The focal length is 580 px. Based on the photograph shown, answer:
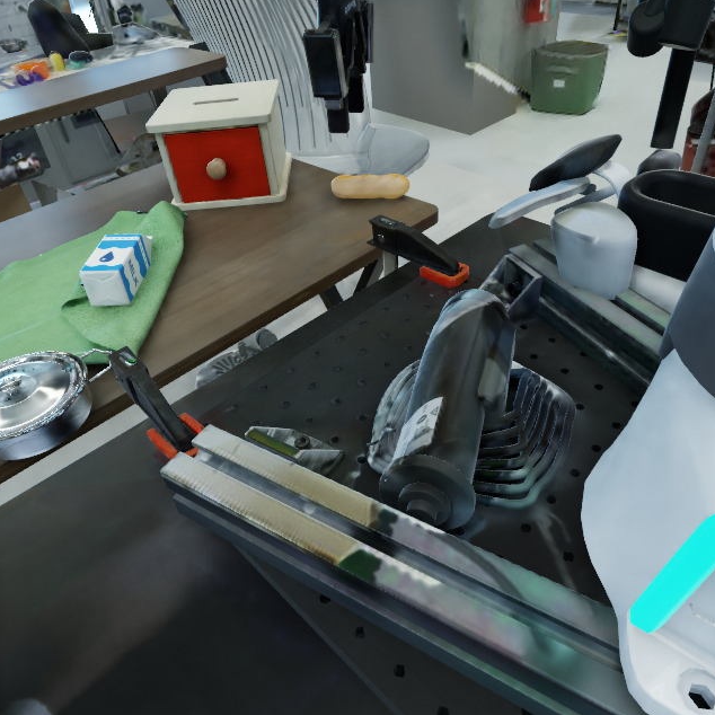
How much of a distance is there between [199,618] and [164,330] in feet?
1.004

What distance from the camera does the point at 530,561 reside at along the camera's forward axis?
0.296 metres

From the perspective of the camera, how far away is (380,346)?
44.2cm

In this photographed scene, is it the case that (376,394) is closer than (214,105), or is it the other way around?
(376,394)

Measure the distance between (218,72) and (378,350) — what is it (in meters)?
0.705

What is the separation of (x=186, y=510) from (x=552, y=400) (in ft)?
0.761

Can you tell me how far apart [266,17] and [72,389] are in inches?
36.33

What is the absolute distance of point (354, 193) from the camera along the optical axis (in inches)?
28.22

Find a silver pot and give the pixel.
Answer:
[84,402]

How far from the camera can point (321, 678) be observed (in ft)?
0.892

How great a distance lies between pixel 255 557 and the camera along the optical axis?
31.1cm

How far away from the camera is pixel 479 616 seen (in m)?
0.238

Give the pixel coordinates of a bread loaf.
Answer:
[358, 190]

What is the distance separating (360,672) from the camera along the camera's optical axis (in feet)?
0.868

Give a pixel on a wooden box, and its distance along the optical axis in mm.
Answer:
[228,123], 670 mm

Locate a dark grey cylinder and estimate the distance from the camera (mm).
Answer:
[479, 350], 358 mm

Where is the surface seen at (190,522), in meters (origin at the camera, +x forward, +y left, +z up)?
(0.345, 0.100, -0.099)

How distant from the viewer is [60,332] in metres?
0.550

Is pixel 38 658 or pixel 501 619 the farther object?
pixel 38 658

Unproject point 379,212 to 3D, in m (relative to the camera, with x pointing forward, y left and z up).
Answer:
(0.692, -0.026, 0.174)

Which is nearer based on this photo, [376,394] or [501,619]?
[501,619]
